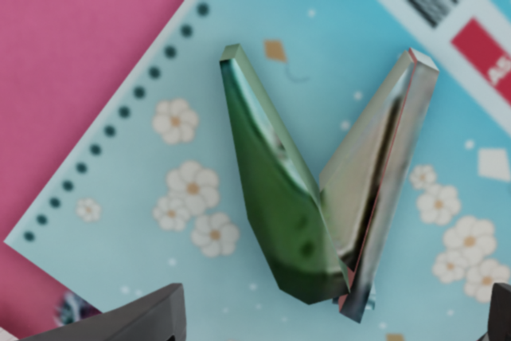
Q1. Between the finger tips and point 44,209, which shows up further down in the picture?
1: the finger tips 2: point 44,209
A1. 1

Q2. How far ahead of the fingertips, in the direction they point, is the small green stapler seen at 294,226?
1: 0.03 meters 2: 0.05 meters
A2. 2

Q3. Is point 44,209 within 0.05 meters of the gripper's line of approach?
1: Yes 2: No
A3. 2

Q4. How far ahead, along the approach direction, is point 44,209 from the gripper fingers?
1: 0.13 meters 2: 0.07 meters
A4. 2

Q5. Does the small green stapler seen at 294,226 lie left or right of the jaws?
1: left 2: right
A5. 1

